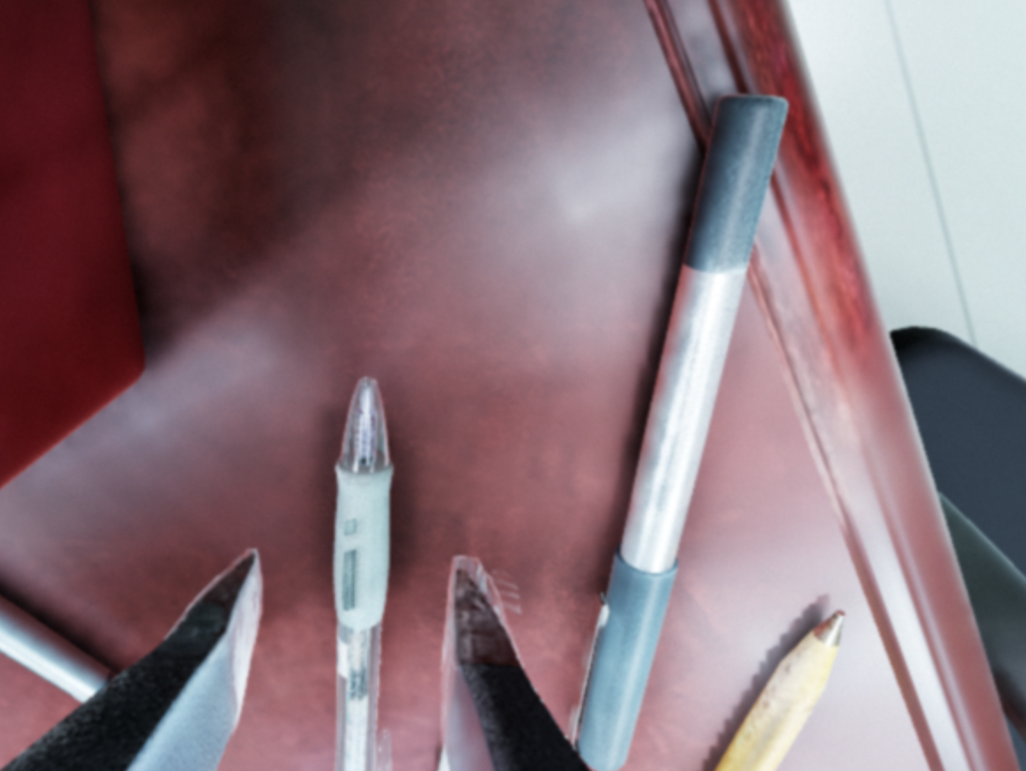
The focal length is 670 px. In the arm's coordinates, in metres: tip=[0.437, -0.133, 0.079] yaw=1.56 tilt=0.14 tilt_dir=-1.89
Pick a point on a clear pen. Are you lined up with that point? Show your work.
Clear pen: pixel (356, 556)
Where the gripper would land: (383, 513)
Offset right in the picture: about -0.004 m
Offset up in the picture: about -0.008 m
Picture right, in the arm's axes = (cos(yaw), sin(yaw)) = (cos(1.56), sin(1.56)) = (0.011, 1.000)
Picture up, in the arm's axes = (-sin(yaw), cos(yaw)) = (-1.000, 0.011)
Move = offset right * picture right + offset up * picture up = -0.004 * (0.011, 1.000) + (-0.008) * (-1.000, 0.011) = (0.008, -0.004) m
Goal = tip + move = (0.437, -0.133) + (0.008, -0.004) = (0.445, -0.137) m
Distance to move = sqrt(0.008^2 + (-0.004)^2) = 0.009 m
Lined up (within 0.02 m)? 0.009 < 0.02, so yes
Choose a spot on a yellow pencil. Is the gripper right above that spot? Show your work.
Yellow pencil: pixel (799, 696)
Where the gripper would land: (383, 513)
Offset right in the picture: about 0.085 m
Offset up in the picture: about -0.027 m
Picture right, in the arm's axes = (cos(yaw), sin(yaw)) = (cos(1.56), sin(1.56)) = (0.011, 1.000)
Picture up, in the arm's axes = (-sin(yaw), cos(yaw)) = (-1.000, 0.011)
Move = offset right * picture right + offset up * picture up = 0.085 * (0.011, 1.000) + (-0.027) * (-1.000, 0.011) = (0.028, 0.085) m
Goal = tip + move = (0.437, -0.133) + (0.028, 0.085) = (0.465, -0.048) m
Distance to move = sqrt(0.028^2 + 0.085^2) = 0.089 m
Lined up (within 0.02 m)? 0.089 >= 0.02, so no
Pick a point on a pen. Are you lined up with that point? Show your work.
Pen: pixel (663, 514)
Where the gripper would land: (383, 513)
Offset right in the picture: about 0.050 m
Offset up in the picture: about 0.012 m
Picture right, in the arm's axes = (cos(yaw), sin(yaw)) = (cos(1.56), sin(1.56)) = (0.011, 1.000)
Picture up, in the arm's axes = (-sin(yaw), cos(yaw)) = (-1.000, 0.011)
Move = offset right * picture right + offset up * picture up = 0.050 * (0.011, 1.000) + 0.012 * (-1.000, 0.011) = (-0.011, 0.050) m
Goal = tip + move = (0.437, -0.133) + (-0.011, 0.050) = (0.426, -0.083) m
Distance to move = sqrt((-0.011)^2 + 0.050^2) = 0.051 m
Lined up (within 0.02 m)? 0.051 >= 0.02, so no
